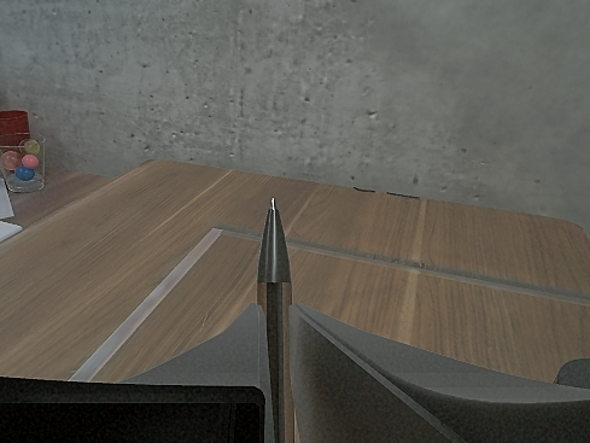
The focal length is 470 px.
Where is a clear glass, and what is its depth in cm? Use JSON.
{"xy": [7, 152], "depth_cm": 89.1}
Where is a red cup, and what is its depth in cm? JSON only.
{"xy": [19, 118], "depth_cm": 97.3}
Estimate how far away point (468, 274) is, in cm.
56.7
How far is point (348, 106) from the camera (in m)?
0.773
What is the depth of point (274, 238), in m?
0.108
